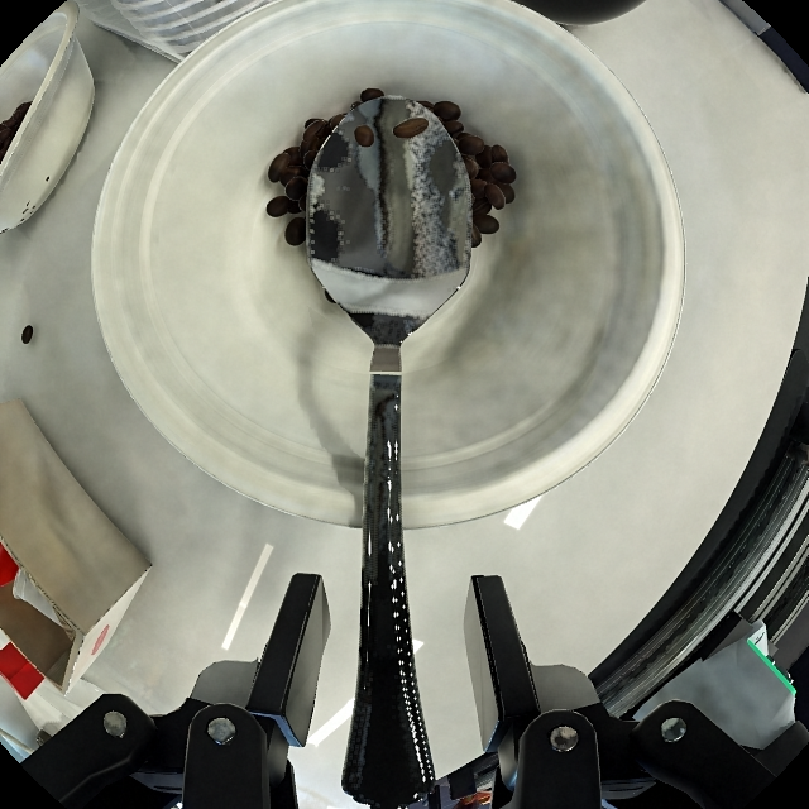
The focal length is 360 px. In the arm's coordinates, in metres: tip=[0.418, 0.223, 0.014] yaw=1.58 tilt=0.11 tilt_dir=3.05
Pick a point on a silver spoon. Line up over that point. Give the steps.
Silver spoon: at (376, 245)
Going straight down, the gripper lands at: (397, 497)
Offset right in the image ≈ -0.006 m
Offset up in the image ≈ 0.089 m
Image right, in the arm's axes = (cos(yaw), sin(yaw)) = (cos(1.58), sin(1.58)) = (-0.009, 1.000)
Image up, in the arm's axes = (-sin(yaw), cos(yaw)) = (-1.000, -0.009)
Move = offset right × image right + offset up × image up = -0.006 × (-0.009, 1.000) + 0.089 × (-1.000, -0.009) = (-0.089, -0.007) m
New position = tip + move = (0.418, 0.223) + (-0.089, -0.007) = (0.329, 0.216) m
Length of the move = √((-0.089)² + (-0.007)²) = 0.089 m
Lined up before the move (within 0.02 m)? 0.089 ≥ 0.02, so no
